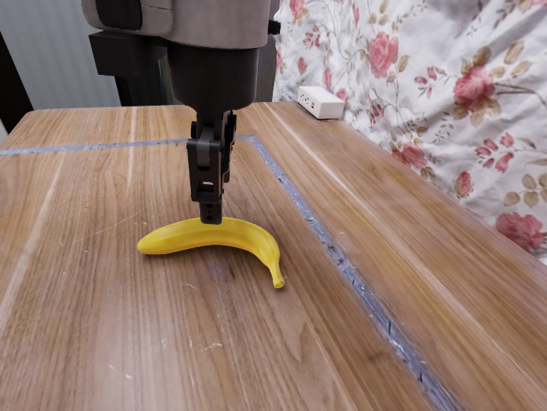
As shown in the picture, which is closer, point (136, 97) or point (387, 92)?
point (387, 92)

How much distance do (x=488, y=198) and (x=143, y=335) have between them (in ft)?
1.64

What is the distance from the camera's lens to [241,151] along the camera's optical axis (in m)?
0.57

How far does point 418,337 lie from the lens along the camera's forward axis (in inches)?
11.28

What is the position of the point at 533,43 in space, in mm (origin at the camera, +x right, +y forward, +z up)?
(314, 345, 195)

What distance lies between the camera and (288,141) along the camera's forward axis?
2.061 ft

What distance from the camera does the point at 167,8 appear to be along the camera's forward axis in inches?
7.45

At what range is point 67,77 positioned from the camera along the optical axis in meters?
1.53

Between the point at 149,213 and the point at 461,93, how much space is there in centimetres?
48.7

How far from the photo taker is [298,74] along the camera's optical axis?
865 millimetres

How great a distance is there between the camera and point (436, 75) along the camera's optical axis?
0.46 metres

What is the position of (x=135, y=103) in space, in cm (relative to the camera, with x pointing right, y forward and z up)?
(-83.7, 173.3, 61.6)

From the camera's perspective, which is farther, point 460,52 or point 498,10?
point 460,52

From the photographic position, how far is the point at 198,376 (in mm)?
242

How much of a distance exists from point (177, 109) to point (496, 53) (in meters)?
0.64

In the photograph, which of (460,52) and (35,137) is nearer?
(460,52)

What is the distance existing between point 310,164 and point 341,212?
0.492ft
